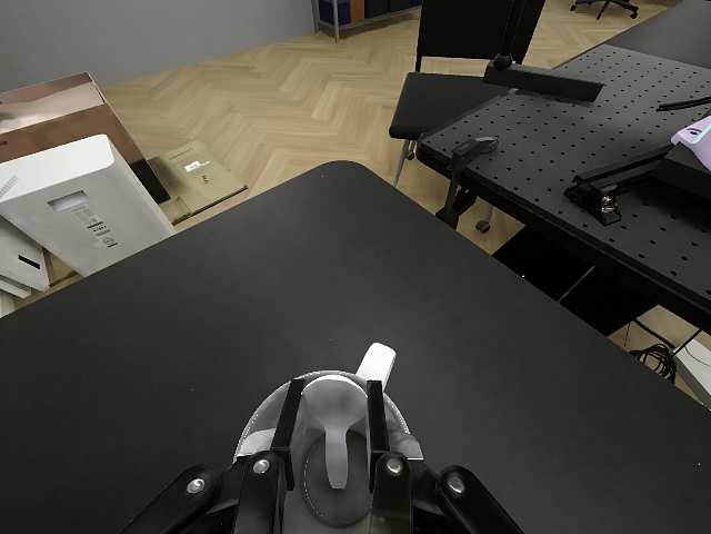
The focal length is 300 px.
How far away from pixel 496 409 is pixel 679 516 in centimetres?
13.3

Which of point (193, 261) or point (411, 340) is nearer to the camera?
point (411, 340)

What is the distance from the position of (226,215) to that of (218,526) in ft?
1.290

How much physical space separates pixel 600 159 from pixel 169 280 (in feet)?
1.967

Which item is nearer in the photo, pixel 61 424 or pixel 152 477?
pixel 152 477

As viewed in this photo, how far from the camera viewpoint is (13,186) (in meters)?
0.898

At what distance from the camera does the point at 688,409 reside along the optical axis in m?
0.259

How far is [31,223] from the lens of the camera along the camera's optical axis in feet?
3.049

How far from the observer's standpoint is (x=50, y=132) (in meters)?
1.138

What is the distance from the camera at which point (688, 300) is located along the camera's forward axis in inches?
11.64

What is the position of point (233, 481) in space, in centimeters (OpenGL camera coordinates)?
(-4.0, -7.0, -9.7)

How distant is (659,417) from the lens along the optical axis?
25.6 cm

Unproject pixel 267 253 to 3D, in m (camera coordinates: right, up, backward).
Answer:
(-0.113, 0.018, -0.380)

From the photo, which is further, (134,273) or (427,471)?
(134,273)

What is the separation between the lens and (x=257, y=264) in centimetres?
36.9

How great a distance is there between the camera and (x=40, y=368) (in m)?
0.298

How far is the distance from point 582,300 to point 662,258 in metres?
0.155

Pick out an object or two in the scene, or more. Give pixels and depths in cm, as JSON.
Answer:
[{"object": "white spoon", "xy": [330, 401], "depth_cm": 14.8}]
